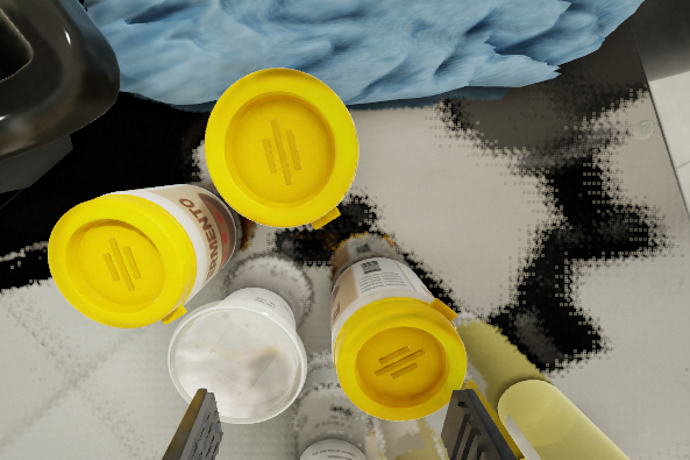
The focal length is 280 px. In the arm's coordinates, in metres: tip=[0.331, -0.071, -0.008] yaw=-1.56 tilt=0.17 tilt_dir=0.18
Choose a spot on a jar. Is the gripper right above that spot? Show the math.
Jar: at (377, 275)
Where the gripper would land: (333, 356)
Offset right in the picture ≈ 0.022 m
Offset up in the picture ≈ 0.030 m
Picture right, in the arm's axes = (cos(yaw), sin(yaw)) = (cos(-1.56), sin(-1.56)) = (0.011, -1.000)
Picture up, in the arm's axes = (-sin(yaw), cos(yaw)) = (1.000, 0.011)
Move = offset right · picture right + offset up · picture up = 0.022 · (0.011, -1.000) + 0.030 · (1.000, 0.011) = (0.030, -0.022) m
Goal = tip + move = (0.331, -0.071) + (0.030, -0.022) = (0.361, -0.093) m
Length of the move = √(0.030² + (-0.022)²) = 0.037 m
Lined up (within 0.02 m)? 0.037 ≥ 0.02, so no
